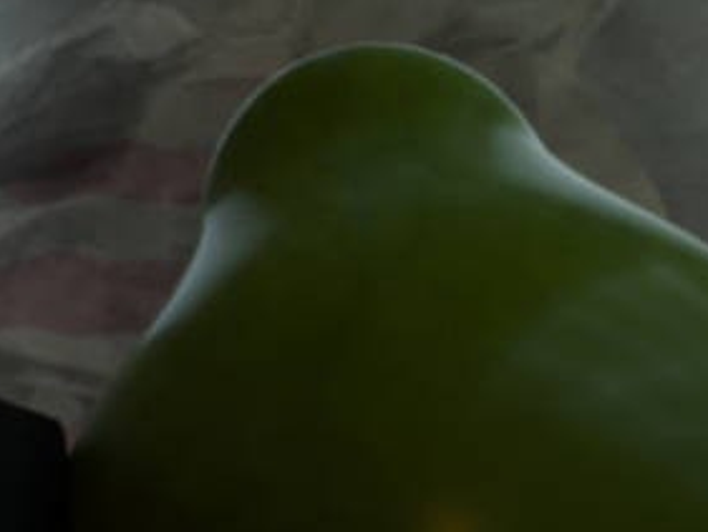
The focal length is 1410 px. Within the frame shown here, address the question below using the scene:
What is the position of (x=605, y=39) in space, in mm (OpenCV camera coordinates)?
(38, -34, 209)

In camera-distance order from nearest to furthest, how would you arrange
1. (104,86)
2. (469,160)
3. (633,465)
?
(633,465), (469,160), (104,86)

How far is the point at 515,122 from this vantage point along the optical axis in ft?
0.409

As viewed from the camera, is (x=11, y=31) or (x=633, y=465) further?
(x=11, y=31)

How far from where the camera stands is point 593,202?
0.100 meters

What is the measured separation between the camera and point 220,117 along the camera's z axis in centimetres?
36.6

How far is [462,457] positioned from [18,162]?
0.979ft

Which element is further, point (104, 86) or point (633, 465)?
point (104, 86)

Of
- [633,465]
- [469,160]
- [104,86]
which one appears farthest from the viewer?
[104,86]

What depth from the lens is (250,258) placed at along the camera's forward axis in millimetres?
100

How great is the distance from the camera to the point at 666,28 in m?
0.205

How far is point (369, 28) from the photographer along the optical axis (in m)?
0.358

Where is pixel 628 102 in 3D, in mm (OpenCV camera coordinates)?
(39, -24, 201)

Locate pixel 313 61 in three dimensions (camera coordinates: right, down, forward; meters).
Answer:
(-0.004, -0.019, 0.129)

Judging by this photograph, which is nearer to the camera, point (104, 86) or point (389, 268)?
point (389, 268)

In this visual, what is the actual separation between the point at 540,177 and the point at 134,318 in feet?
0.744

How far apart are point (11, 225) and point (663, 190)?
8.05 inches

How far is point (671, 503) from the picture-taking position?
0.079 metres

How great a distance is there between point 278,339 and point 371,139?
0.030 m

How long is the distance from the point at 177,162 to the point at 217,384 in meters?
0.275

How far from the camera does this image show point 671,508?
7.9 cm

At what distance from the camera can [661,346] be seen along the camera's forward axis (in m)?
0.085
